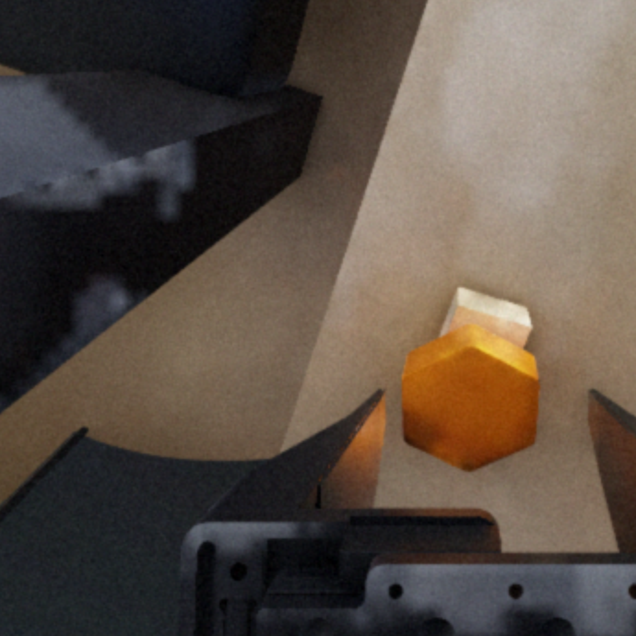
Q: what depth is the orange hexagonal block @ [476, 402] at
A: Around 6.6 in.
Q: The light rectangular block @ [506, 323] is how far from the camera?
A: Depth: 6.5 in.
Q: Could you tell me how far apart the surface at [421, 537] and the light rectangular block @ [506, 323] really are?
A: Close to 3.5 in.
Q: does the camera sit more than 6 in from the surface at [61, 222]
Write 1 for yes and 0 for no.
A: 1
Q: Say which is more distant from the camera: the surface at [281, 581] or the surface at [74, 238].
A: The surface at [74, 238], by depth.
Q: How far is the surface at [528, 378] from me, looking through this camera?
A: Estimated at 6.1 in.
